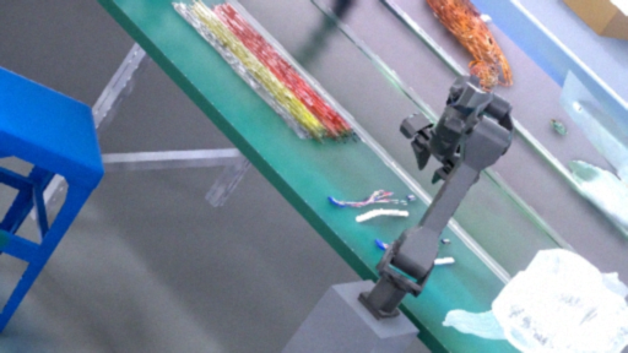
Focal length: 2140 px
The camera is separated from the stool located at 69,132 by 4.5 metres.
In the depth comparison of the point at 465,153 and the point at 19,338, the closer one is the point at 465,153.
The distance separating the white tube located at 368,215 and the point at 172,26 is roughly 0.6 metres.
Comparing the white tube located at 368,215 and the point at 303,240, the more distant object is the point at 303,240.
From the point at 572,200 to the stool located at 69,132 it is 1.3 metres.
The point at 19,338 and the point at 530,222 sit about 1.2 metres from each other.
